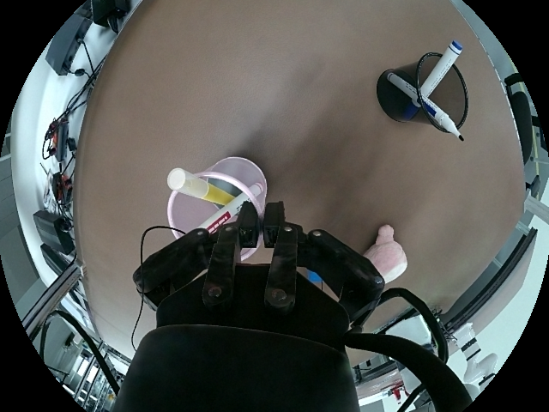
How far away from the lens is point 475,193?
25.8 cm

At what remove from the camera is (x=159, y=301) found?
0.074 meters

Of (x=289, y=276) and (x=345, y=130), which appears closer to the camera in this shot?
(x=289, y=276)

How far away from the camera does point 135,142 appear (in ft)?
0.797

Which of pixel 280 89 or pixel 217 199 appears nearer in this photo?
pixel 217 199

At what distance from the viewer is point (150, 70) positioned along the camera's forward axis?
7.72 inches

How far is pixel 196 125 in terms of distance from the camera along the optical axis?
0.236m

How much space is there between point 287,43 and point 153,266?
27.6 cm

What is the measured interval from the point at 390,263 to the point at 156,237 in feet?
1.352

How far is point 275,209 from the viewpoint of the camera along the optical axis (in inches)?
6.29

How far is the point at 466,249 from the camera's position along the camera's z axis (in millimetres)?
321

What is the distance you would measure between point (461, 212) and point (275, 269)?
454 millimetres

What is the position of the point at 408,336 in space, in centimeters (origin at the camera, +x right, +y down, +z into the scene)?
(37.7, 36.7, 35.6)

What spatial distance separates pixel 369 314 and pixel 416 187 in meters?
0.281

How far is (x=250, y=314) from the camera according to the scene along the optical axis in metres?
0.066

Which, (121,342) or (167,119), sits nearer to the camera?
(167,119)

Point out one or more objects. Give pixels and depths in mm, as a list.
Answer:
- power supply [60,244]: 317 mm
- white marker [428,89]: 143 mm
- yellow highlighter [223,197]: 184 mm

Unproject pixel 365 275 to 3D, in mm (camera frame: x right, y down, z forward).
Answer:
(43, 33, 80)
